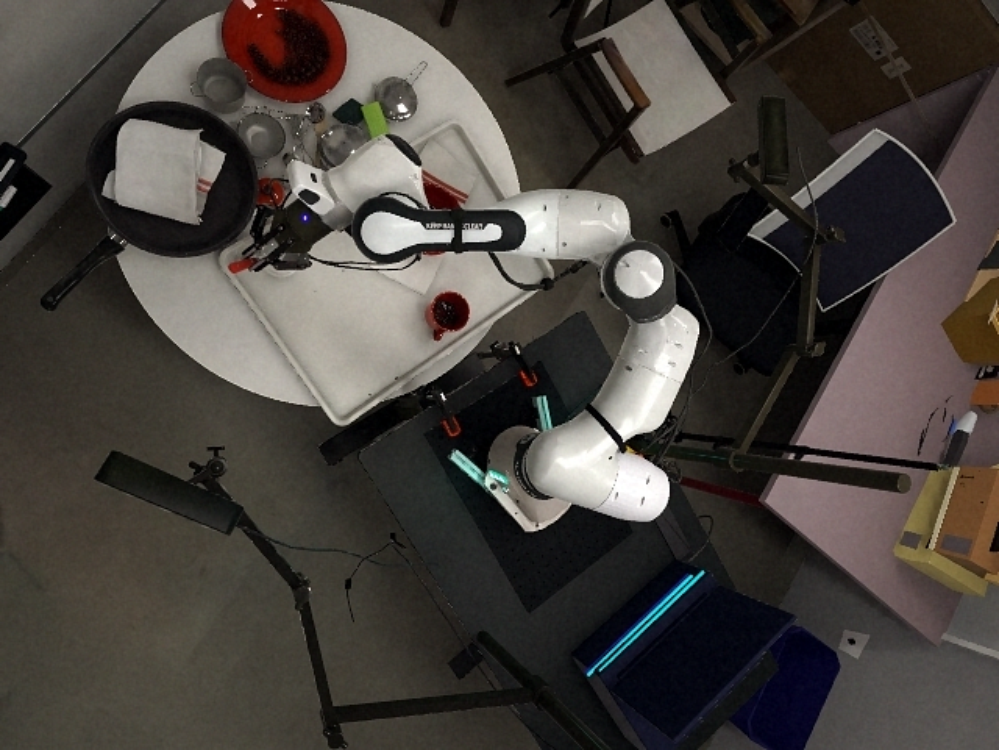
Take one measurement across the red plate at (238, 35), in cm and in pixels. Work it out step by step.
Physical span ≈ 25.4 cm
Edge pixels: (224, 51), (346, 51)
Span in the image = 346 − 224 = 122 px
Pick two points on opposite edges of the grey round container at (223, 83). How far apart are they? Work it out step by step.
Physical span ≈ 10.4 cm
Edge pixels: (206, 104), (238, 65)
Span in the image = √((238 − 206)² + (104 − 65)²) = 50 px
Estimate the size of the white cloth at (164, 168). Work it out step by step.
Physical span ≈ 17.9 cm
Edge pixels: (152, 213), (176, 128)
Span in the image = √((176 − 152)² + (213 − 128)²) = 88 px
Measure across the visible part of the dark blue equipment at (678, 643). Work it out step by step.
Physical span ≈ 38.0 cm
Edge pixels: (609, 713), (732, 590)
Span in the image = √((732 − 609)² + (713 − 590)²) = 174 px
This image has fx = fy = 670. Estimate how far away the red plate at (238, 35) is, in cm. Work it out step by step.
Depth = focal length × physical span ÷ span in the image = 670 × 25.4 ÷ 122 = 139.5 cm
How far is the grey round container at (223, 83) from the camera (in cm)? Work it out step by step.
Depth = focal length × physical span ÷ span in the image = 670 × 10.4 ÷ 50 = 139.4 cm
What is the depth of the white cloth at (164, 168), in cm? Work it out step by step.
Depth = focal length × physical span ÷ span in the image = 670 × 17.9 ÷ 88 = 136.3 cm
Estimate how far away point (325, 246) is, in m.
1.495
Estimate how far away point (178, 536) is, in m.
2.032
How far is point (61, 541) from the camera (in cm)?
192.3
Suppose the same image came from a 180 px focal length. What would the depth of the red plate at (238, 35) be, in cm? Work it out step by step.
Depth = focal length × physical span ÷ span in the image = 180 × 25.4 ÷ 122 = 37.5 cm
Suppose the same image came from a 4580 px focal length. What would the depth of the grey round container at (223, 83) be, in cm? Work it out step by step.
Depth = focal length × physical span ÷ span in the image = 4580 × 10.4 ÷ 50 = 952.6 cm
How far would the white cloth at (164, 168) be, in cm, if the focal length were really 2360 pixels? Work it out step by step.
Depth = focal length × physical span ÷ span in the image = 2360 × 17.9 ÷ 88 = 480.0 cm
